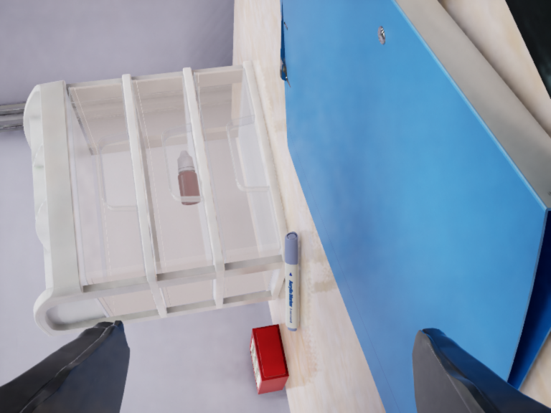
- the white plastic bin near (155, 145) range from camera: 25.6 in
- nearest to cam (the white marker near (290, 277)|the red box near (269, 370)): the white marker
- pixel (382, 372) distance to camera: 14.0 in
